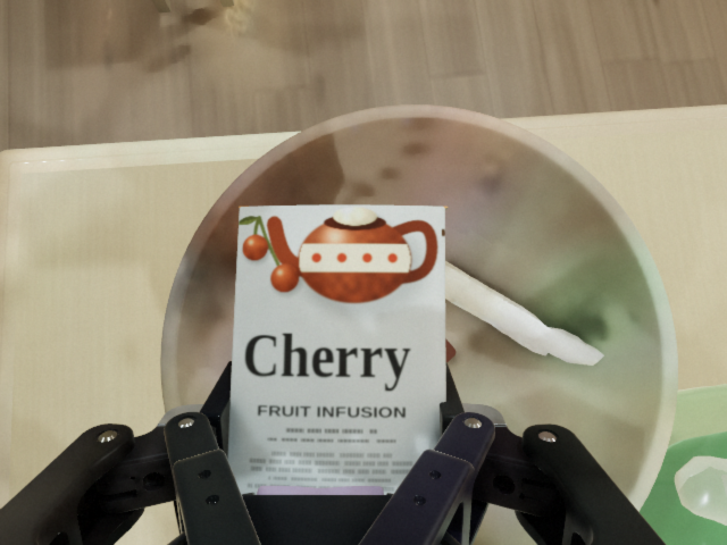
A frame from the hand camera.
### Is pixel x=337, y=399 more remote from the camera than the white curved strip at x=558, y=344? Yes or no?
no

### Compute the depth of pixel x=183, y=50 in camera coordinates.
123.6 centimetres

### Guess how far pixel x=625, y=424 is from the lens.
27.5 centimetres

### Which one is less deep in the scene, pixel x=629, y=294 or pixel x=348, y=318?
pixel x=348, y=318

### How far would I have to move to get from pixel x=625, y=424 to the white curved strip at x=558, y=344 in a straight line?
6.4 centimetres

